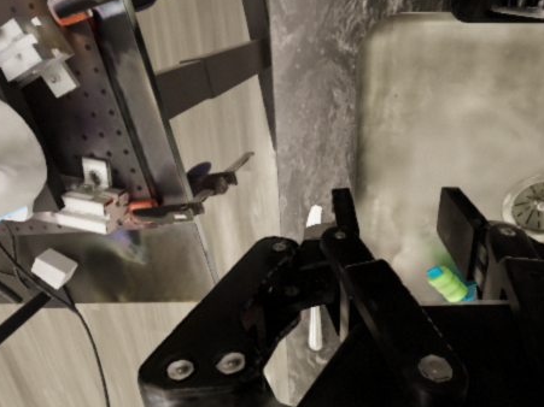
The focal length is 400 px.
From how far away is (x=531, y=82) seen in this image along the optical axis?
1.548 ft

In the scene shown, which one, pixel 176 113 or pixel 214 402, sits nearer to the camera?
pixel 214 402

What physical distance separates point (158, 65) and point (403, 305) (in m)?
1.44

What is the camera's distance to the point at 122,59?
49.0 cm

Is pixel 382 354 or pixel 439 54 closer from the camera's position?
pixel 382 354

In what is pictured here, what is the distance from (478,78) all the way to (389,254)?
11.68 inches

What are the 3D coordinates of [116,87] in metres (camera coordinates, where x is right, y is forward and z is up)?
(-0.185, 0.504, 0.140)

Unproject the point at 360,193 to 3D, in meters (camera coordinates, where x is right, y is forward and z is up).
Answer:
(0.132, 0.587, 0.015)

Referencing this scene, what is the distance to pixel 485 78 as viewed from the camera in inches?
19.07

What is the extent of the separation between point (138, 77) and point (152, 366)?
18.55 inches

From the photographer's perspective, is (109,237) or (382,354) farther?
(109,237)

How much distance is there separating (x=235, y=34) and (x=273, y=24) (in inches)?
37.32

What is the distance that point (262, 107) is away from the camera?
134.9 cm

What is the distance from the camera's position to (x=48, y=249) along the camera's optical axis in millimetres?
658

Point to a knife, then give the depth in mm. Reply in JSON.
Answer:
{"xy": [319, 343], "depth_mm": 558}

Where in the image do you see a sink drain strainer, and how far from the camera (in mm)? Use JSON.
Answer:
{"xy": [534, 199], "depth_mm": 563}

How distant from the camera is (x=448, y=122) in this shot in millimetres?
522

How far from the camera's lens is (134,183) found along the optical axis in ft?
1.81

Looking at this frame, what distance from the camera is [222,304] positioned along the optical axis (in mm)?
98
